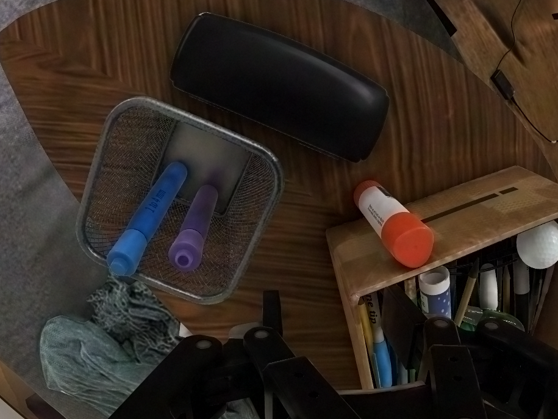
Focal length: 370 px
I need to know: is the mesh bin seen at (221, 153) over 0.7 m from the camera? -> No.
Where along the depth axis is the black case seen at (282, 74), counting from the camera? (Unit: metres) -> I'd say 0.241 m.
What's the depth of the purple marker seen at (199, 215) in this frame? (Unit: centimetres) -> 23.2 cm from the camera.
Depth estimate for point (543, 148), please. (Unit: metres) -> Approximately 1.289 m.
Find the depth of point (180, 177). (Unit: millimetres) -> That's 272 mm.
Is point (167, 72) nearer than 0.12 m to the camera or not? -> No.
